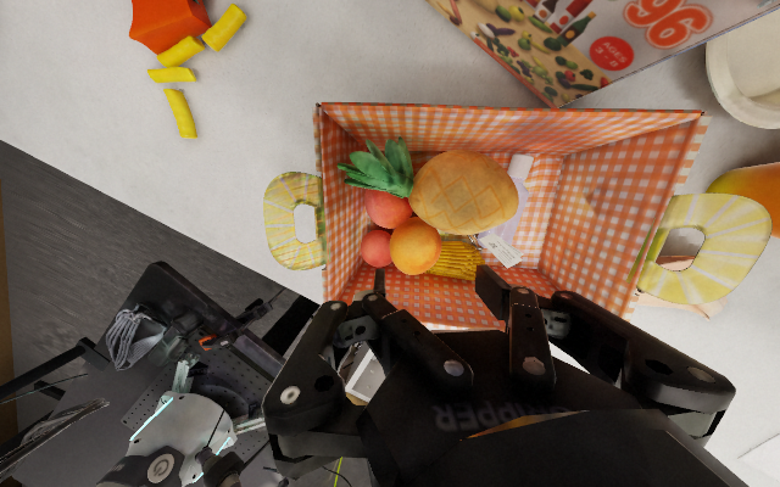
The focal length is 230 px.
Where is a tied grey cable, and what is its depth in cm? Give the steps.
Pixel: (132, 351)
Edges: (115, 320), (147, 352)
Size in pixels = sqrt((147 - 115)**2 + (352 - 320)**2) = 45 px
Physical size ~ 9.9 cm
Depth = focal length * physical size / size in pixels = 230 * 9.9 / 45 = 50.6 cm
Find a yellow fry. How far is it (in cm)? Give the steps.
Pixel: (223, 32)
Edges: (209, 46), (241, 9)
Size in pixels = sqrt((241 - 209)**2 + (46 - 9)**2) = 49 px
Physical size ~ 5.0 cm
Depth = focal length * physical size / size in pixels = 230 * 5.0 / 49 = 23.5 cm
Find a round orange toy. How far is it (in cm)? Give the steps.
Pixel: (412, 234)
Edges: (392, 261), (437, 231)
Size in pixels = sqrt((437 - 392)**2 + (261 - 231)**2) = 54 px
Physical size ~ 5.5 cm
Depth = focal length * physical size / size in pixels = 230 * 5.5 / 54 = 23.4 cm
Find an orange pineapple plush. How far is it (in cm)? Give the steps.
Pixel: (464, 180)
Edges: (367, 145), (512, 217)
Size in pixels = sqrt((512 - 367)**2 + (217 - 145)**2) = 162 px
Physical size ~ 13.5 cm
Depth = focal length * physical size / size in pixels = 230 * 13.5 / 162 = 19.2 cm
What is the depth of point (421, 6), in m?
0.22
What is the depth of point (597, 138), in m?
0.19
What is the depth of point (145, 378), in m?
0.58
